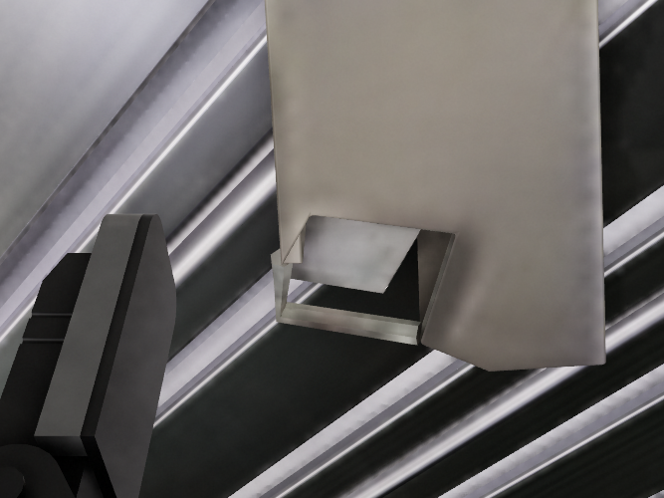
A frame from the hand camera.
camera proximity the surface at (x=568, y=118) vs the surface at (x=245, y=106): The surface at (x=568, y=118).
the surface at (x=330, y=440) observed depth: 24.1 cm.
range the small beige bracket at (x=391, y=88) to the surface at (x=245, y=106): 3.1 cm.
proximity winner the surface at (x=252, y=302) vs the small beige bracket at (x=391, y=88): The small beige bracket at (x=391, y=88).
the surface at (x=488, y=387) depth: 20.7 cm.
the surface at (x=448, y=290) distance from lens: 14.2 cm.
